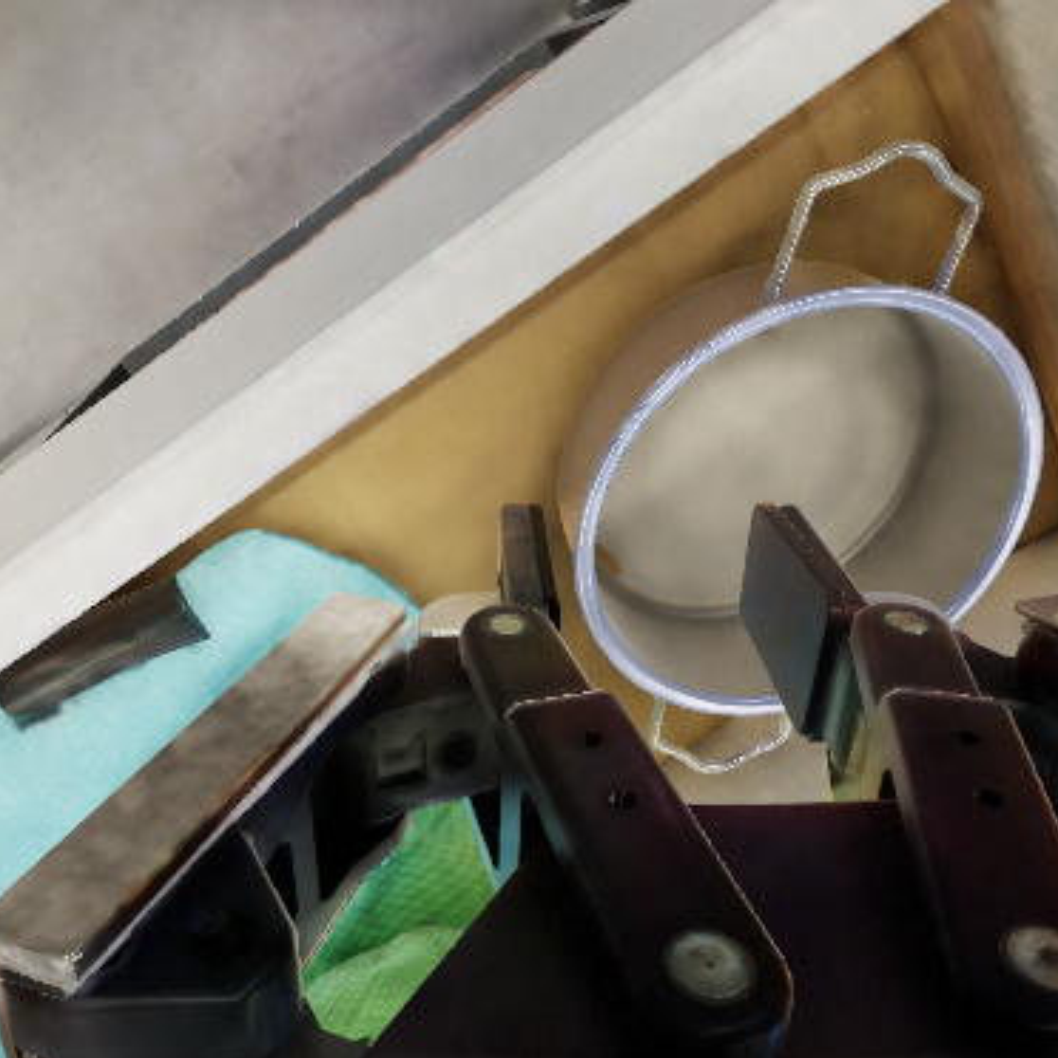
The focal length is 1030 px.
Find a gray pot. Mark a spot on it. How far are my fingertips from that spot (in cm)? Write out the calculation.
Where the fingertips would meet: pixel (642, 549), depth ≈ 17.3 cm
Gray pot: pixel (655, 447), depth ≈ 22.7 cm
Forward = object depth − fingertip depth = 22.7 − 17.3 = 5.4 cm
Right of the fingertips ≈ 1.2 cm
Down from the fingertips ≈ -2.2 cm
Distance = √(forward² + right² + down²) = √(5.4² + 1.2² + (-2.2)²) = 6.0 cm
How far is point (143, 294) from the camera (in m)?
0.673
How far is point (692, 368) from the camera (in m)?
0.183
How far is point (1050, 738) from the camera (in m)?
0.121
